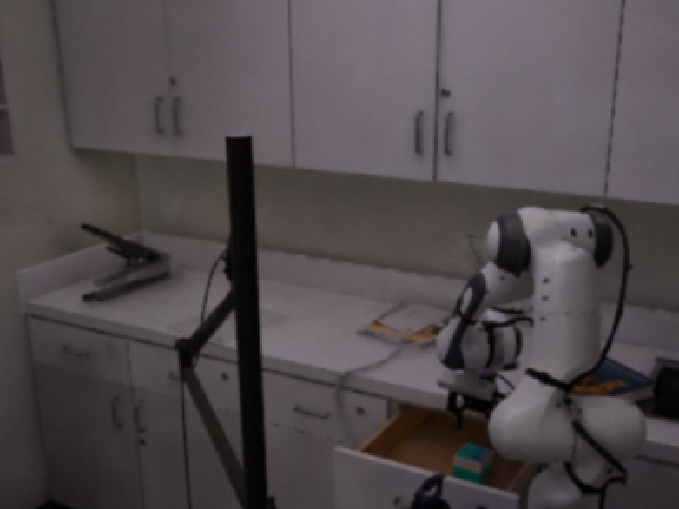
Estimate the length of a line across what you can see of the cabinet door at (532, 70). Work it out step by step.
Physical size ≈ 43.7 cm
Endpoints: (439, 68), (616, 73)
Size in pixels = √((616 − 439)² + (73 − 68)²) = 177 px
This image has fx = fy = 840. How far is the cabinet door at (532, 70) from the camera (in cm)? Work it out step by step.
Distance = focal length × physical size ÷ size in pixels = 840 × 43.7 ÷ 177 = 207.4 cm
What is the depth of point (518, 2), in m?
2.002
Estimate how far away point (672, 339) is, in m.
2.362
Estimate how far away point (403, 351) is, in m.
2.364
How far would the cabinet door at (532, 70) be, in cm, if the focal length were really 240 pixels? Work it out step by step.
Distance = focal length × physical size ÷ size in pixels = 240 × 43.7 ÷ 177 = 59.3 cm
